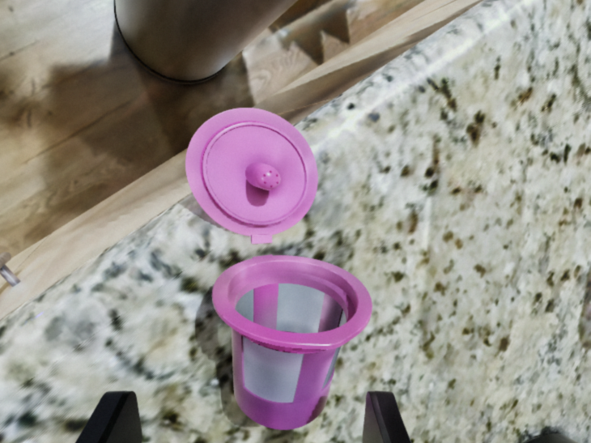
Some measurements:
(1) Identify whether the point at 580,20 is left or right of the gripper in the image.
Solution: right
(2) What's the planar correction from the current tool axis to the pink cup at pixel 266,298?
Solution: right by 0.3cm, up by 1.2cm
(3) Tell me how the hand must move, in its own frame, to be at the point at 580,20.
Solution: right by 17.0cm, up by 12.5cm, forward by 13.3cm
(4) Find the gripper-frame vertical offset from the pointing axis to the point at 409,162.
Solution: up by 5.8cm
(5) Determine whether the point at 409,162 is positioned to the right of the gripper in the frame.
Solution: yes
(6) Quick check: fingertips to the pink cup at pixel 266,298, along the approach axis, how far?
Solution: 3.9cm
